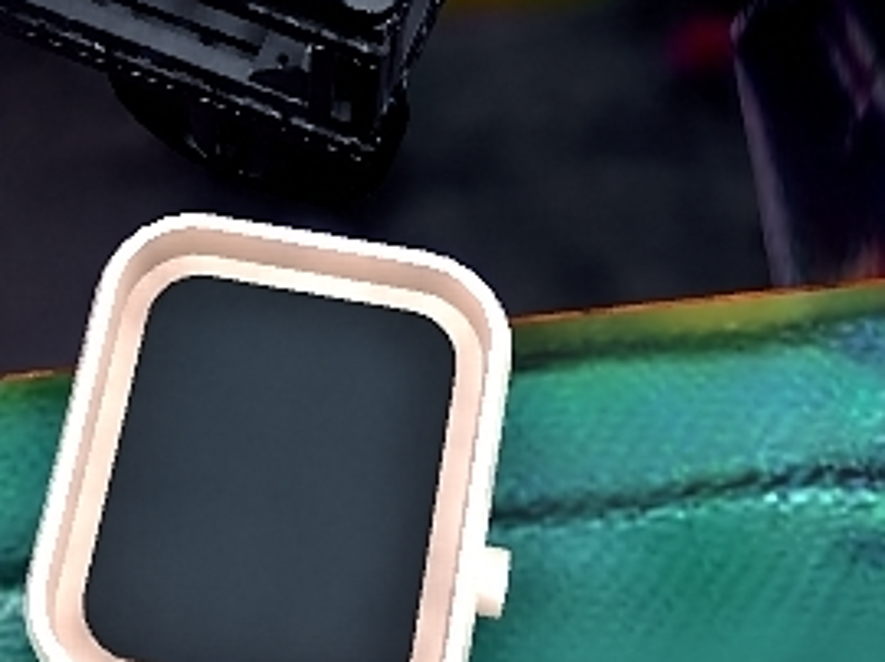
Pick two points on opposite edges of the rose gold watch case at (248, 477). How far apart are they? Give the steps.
True span ≈ 3.8 cm
Endpoints: (59, 441), (488, 524)
Apparent span = √((488 − 59)² + (524 − 441)²) = 437 px
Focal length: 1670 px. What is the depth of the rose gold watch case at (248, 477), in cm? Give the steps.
Distance from the camera = focal length × true span ÷ apparent span = 1670 × 3.8 ÷ 437 = 14.5 cm
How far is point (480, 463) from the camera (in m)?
0.14
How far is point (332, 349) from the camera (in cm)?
15.3
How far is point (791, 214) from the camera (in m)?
0.96
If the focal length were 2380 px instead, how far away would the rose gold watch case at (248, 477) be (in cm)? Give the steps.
Distance from the camera = focal length × true span ÷ apparent span = 2380 × 3.8 ÷ 437 = 20.7 cm
